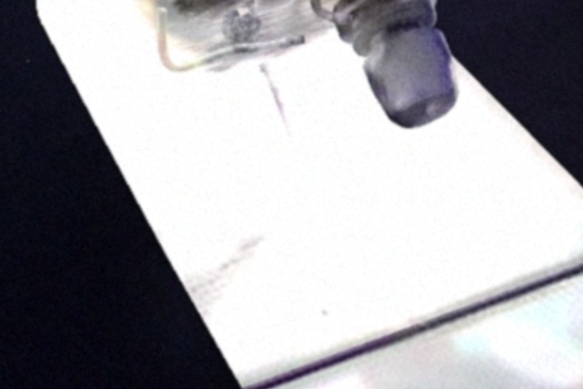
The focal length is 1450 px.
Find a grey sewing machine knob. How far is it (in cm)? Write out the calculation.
Position in the image: (378, 27)
Edge pixels: (363, 68), (439, 30)
Size in pixels = √((439 - 363)² + (68 - 30)²) = 85 px
Real size ≈ 2.0 cm
Depth = focal length × real size / size in pixels = 1450 × 2.0 / 85 = 34.1 cm
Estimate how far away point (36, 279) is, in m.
0.46
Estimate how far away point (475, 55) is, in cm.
48.1
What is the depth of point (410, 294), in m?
0.46
